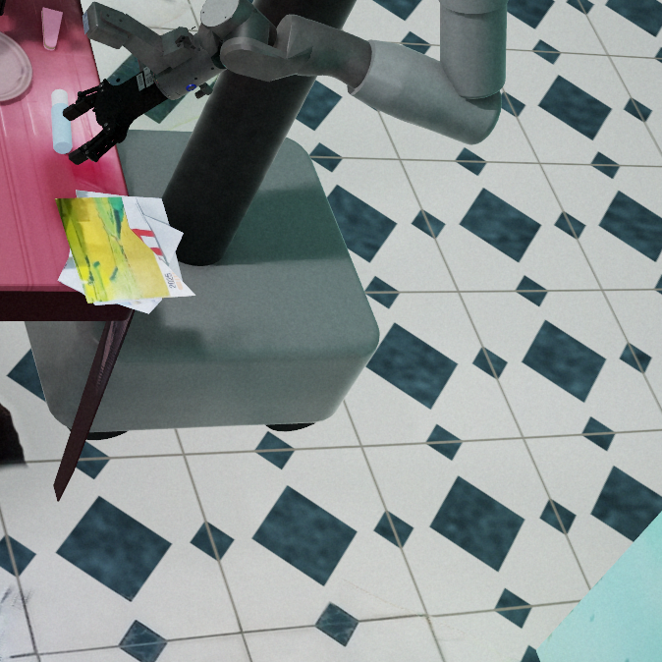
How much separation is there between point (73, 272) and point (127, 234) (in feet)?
0.37

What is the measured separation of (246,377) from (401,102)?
28.60 inches

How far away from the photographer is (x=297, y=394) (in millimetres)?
3078

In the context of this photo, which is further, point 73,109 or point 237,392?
point 237,392

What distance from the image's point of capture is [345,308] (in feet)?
10.10

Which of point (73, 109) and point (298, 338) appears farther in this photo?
point (298, 338)

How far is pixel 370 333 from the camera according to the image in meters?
3.07

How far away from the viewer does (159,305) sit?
2929 millimetres

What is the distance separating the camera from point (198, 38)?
2343 mm

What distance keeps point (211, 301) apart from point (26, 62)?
0.49 m

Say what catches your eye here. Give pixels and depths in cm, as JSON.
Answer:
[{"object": "pink sanding block", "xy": [48, 16], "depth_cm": 280.1}, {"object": "paper sheets", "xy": [111, 275], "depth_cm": 253.3}]

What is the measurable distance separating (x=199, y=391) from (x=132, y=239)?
1.487ft

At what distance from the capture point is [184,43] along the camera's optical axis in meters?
2.33

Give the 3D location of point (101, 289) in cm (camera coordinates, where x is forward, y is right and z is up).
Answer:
(251.1, -30.2, 5.5)

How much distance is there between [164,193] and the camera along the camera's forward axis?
2.99m

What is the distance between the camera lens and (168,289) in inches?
100.65

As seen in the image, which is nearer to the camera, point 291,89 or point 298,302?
point 291,89

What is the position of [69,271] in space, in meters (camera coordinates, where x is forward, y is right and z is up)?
(2.512, -0.345, 0.078)
